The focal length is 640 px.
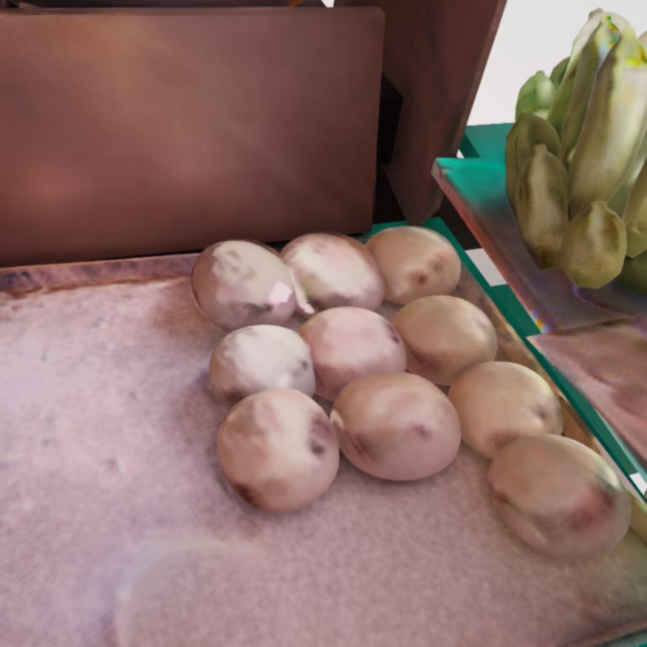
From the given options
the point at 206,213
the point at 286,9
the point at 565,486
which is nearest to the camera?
the point at 565,486

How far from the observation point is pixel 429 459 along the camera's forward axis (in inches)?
14.50

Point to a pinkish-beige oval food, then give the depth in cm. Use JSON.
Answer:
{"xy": [372, 422], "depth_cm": 36.9}

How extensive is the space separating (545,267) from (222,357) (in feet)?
0.685

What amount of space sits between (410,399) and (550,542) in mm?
107

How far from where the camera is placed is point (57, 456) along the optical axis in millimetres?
377

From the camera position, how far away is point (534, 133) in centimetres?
40.5

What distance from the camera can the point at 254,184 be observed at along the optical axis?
528 mm

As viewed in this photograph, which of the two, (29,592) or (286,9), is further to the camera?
(286,9)

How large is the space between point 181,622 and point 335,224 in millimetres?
352

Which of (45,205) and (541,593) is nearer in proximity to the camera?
(541,593)

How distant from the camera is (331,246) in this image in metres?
0.492

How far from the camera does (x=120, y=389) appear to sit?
16.40 inches

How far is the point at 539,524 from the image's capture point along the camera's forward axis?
0.344 meters

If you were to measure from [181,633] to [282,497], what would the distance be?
0.083 metres

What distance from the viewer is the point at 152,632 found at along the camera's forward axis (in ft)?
1.036

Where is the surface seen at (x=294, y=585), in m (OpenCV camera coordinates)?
(-0.016, 0.140, 0.340)

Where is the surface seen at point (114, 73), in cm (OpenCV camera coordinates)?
(-15.1, -18.0, 45.9)
